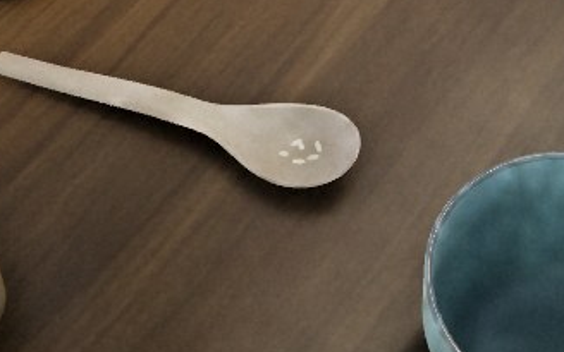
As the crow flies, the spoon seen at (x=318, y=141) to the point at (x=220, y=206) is 45 mm.
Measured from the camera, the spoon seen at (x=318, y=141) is 485 mm away.
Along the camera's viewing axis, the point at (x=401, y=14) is 523 mm out.
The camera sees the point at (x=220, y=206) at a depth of 473 mm.
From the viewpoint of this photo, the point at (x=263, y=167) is 477 mm away.
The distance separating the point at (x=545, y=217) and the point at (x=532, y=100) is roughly 71 mm.
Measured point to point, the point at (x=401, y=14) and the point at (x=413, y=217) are 94 mm apart.
